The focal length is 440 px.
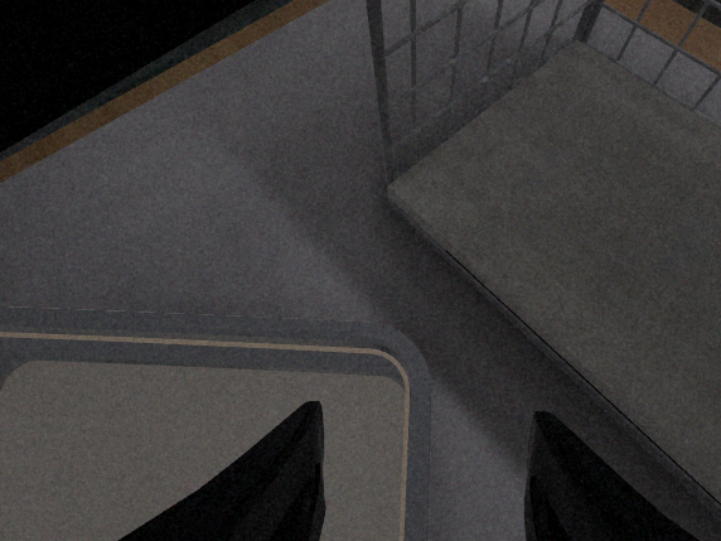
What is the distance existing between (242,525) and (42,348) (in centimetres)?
17.3

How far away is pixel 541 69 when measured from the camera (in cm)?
22.5

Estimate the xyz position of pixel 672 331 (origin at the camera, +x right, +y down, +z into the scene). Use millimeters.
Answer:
(128, 25, 167)

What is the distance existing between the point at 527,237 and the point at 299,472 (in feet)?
0.490

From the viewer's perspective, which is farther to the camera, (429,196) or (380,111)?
(429,196)

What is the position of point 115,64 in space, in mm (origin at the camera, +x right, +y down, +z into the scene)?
(-534, -460, 1016)

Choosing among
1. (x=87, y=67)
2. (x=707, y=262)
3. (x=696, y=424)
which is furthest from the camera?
(x=87, y=67)

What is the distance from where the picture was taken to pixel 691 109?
0.215 meters

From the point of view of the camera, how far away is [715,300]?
0.168m

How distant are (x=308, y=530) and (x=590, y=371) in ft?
0.427

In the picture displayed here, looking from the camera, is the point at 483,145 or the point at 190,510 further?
the point at 483,145

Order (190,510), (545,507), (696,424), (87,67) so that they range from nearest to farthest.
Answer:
(190,510), (545,507), (696,424), (87,67)

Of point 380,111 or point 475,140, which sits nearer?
point 380,111

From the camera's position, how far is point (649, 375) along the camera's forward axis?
16.2 centimetres

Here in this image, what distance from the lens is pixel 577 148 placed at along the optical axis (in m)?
0.204

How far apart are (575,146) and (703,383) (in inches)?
4.67

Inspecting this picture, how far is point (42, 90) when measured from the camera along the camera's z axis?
38.10 inches

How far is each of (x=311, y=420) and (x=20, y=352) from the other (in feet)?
0.581

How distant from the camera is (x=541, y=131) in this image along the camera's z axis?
0.210 m

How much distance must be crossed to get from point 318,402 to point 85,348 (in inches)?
5.17

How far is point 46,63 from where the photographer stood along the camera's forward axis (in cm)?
93.9

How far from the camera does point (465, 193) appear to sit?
0.202 metres

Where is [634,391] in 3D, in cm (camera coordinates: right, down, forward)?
(10.7, 4.7, 16.1)
